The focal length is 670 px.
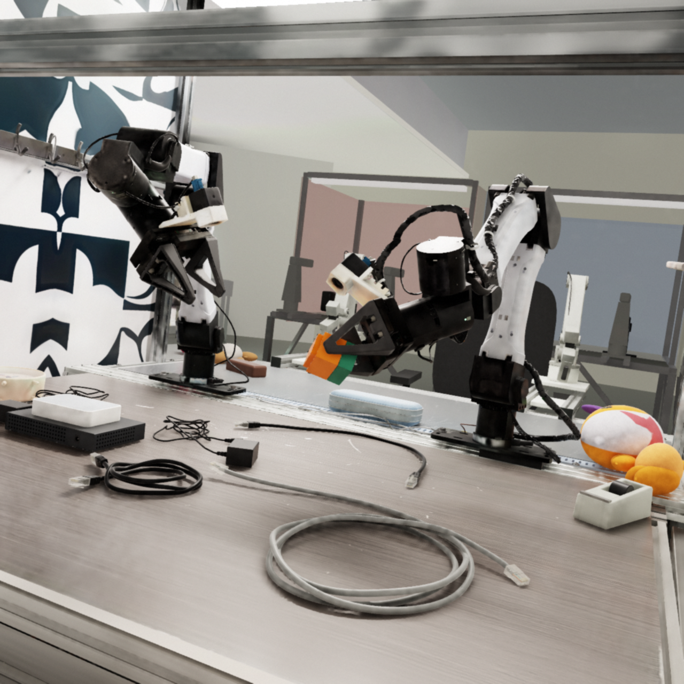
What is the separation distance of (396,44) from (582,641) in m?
0.46

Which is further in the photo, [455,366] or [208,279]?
[455,366]

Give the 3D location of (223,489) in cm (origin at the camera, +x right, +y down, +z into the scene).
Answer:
(-14.0, 17.4, 78.7)

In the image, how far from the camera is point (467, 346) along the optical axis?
272.6 centimetres

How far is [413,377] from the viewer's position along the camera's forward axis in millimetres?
2509

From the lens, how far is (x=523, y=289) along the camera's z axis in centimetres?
107.3

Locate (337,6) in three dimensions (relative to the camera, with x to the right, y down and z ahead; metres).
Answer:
(-0.002, -0.179, 0.355)

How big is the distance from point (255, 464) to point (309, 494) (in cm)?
13.0

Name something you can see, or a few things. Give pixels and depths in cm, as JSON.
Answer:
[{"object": "blue grey case", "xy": [370, 402], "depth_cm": 125.9}, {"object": "white network switch", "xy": [62, 407], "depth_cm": 89.5}, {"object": "orange plush toy", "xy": [643, 444], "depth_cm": 103.9}, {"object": "black coiled cable", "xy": [177, 469], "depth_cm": 81.2}, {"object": "white tape dispenser", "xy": [603, 513], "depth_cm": 80.2}, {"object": "grey coiled network cable", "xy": [385, 608], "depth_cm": 52.5}]

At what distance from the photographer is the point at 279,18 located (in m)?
0.37

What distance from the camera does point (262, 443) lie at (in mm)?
1016

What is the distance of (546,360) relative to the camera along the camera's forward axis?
2.63 meters

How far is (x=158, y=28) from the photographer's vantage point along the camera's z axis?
1.325ft

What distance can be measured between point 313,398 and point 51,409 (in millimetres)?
617

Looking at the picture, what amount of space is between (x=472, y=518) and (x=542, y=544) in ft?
0.29

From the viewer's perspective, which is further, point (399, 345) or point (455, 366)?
point (455, 366)

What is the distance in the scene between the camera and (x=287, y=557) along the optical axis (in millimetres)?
615

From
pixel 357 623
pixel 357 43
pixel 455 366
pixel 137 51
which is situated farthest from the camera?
pixel 455 366
